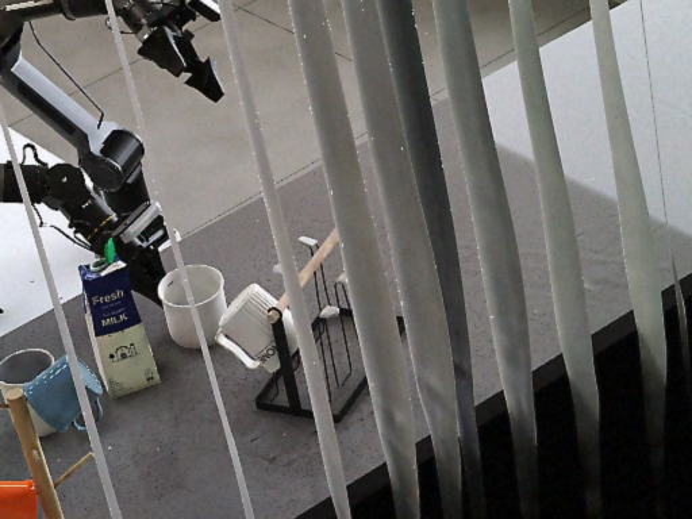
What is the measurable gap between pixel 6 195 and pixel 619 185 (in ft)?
2.874

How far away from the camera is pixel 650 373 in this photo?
294.9cm

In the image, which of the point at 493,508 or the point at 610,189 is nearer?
the point at 493,508

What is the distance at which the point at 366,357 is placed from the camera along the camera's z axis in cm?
264.0

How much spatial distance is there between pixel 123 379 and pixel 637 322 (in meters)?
0.716

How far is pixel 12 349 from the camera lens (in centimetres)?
309.4

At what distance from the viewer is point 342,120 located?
7.931 feet

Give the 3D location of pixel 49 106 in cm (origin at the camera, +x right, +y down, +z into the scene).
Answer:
(-46.7, -24.2, 332.7)

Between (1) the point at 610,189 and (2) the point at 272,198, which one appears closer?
(2) the point at 272,198

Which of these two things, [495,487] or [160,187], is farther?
[495,487]

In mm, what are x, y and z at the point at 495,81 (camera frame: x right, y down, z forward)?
(247, -294, 3498)

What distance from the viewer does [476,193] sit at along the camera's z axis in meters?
2.643

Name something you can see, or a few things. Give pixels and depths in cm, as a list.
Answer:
- black wire cup rack (273,315): 274.8 cm
- white ribbed mug (253,330): 279.9 cm
- wooden mug tree (47,502): 258.9 cm

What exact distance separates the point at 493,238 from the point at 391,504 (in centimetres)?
42.4

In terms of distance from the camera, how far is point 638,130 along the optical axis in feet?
10.830

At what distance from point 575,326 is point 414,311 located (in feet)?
0.844

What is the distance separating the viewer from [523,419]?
2812 millimetres

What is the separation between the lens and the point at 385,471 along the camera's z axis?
275.1 centimetres
